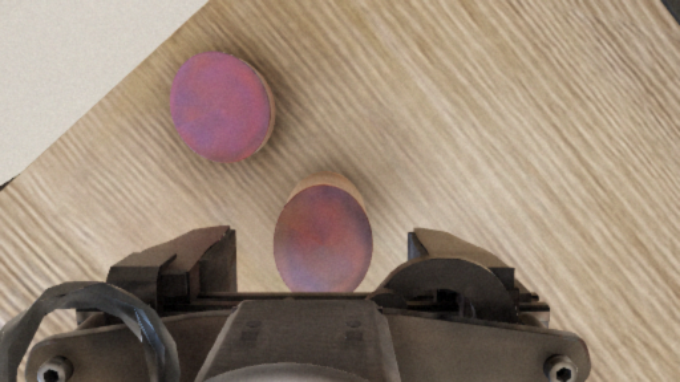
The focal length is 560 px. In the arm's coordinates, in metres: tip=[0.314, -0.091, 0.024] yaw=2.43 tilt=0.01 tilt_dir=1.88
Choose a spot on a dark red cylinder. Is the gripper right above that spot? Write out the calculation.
Dark red cylinder: pixel (334, 259)
Where the gripper would land: (323, 245)
Offset right in the picture ≈ 0.004 m
Offset up in the picture ≈ -0.005 m
Picture right, in the arm's axes = (cos(yaw), sin(yaw)) = (cos(2.43), sin(2.43)) = (-0.757, 0.653)
Picture up, in the arm's axes = (-sin(yaw), cos(yaw)) = (-0.653, -0.757)
Move = offset right · picture right + offset up · picture up = 0.004 · (-0.757, 0.653) + (-0.005) · (-0.653, -0.757) = (0.000, 0.006) m
Target = tip + move = (0.314, -0.091) + (0.000, 0.006) = (0.314, -0.085) m
Distance to move = √(0.000² + 0.006²) = 0.006 m
Lined up (within 0.02 m)? 0.006 < 0.02, so yes
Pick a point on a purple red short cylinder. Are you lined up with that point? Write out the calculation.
Purple red short cylinder: pixel (213, 94)
Where the gripper would land: (323, 245)
Offset right in the picture ≈ -0.040 m
Offset up in the picture ≈ 0.050 m
Picture right, in the arm's axes = (cos(yaw), sin(yaw)) = (cos(2.43), sin(2.43)) = (-0.757, 0.653)
Picture up, in the arm's axes = (-sin(yaw), cos(yaw)) = (-0.653, -0.757)
Move = offset right · picture right + offset up · picture up = -0.040 · (-0.757, 0.653) + 0.050 · (-0.653, -0.757) = (-0.002, -0.064) m
Target = tip + move = (0.314, -0.091) + (-0.002, -0.064) = (0.312, -0.155) m
Distance to move = √((-0.002)² + (-0.064)²) = 0.064 m
Lined up (within 0.02 m)? 0.064 ≥ 0.02, so no
